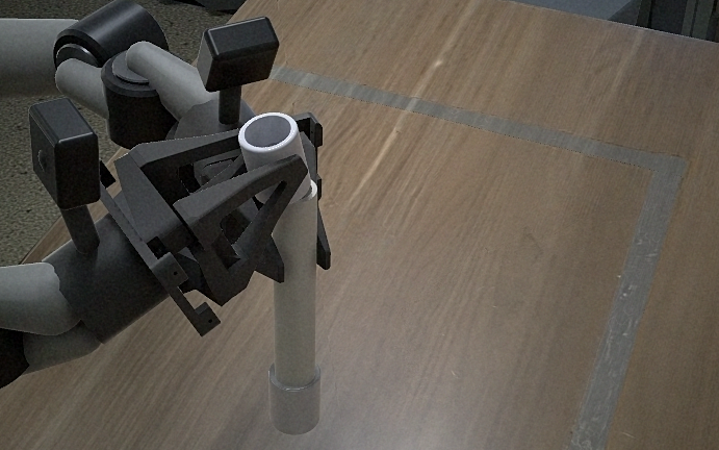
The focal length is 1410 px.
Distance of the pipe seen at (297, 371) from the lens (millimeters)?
About 884mm
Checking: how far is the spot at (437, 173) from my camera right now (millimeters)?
About 1225mm
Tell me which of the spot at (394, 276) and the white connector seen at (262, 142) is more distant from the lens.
The spot at (394, 276)
